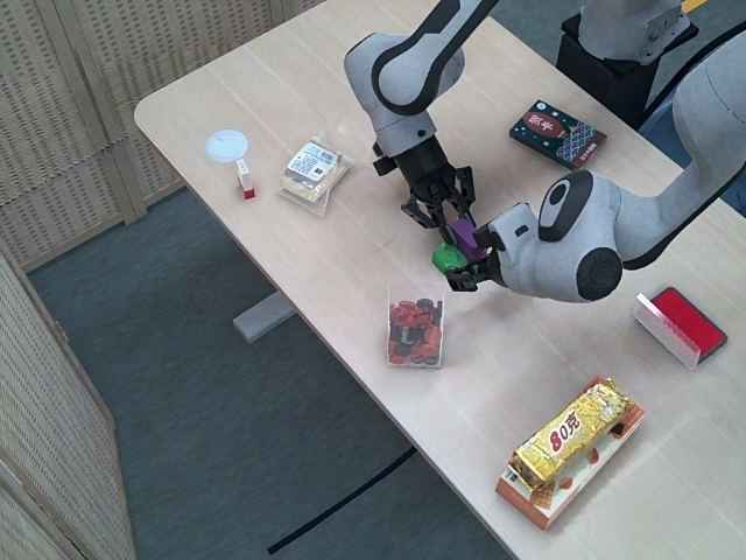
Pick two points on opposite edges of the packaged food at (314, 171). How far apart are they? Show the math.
Real span ≈ 11.7 cm
Edge pixels: (296, 202), (330, 147)
Apparent span = √((330 - 296)² + (202 - 147)²) = 65 px
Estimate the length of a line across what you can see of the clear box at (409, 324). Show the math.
Real span ≈ 7.9 cm
Edge pixels: (388, 324), (442, 324)
Apparent span = 442 - 388 = 54 px
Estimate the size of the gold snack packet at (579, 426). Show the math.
Real span ≈ 19.2 cm
Edge pixels: (518, 478), (621, 392)
Apparent span = √((621 - 518)² + (478 - 392)²) = 134 px
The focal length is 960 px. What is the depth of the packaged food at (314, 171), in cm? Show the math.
Depth = focal length × real span / apparent span = 960 × 11.7 / 65 = 172.8 cm
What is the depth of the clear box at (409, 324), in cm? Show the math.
Depth = focal length × real span / apparent span = 960 × 7.9 / 54 = 140.4 cm
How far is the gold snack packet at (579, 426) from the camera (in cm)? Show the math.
Depth = focal length × real span / apparent span = 960 × 19.2 / 134 = 137.6 cm
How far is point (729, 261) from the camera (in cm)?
158.0
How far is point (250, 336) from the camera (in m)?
2.318
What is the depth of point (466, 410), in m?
1.440
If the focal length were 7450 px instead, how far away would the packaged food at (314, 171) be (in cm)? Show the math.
Depth = focal length × real span / apparent span = 7450 × 11.7 / 65 = 1341.0 cm
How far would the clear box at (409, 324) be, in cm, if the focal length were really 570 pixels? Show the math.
Depth = focal length × real span / apparent span = 570 × 7.9 / 54 = 83.4 cm
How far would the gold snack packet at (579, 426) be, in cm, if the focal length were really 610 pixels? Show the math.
Depth = focal length × real span / apparent span = 610 × 19.2 / 134 = 87.4 cm
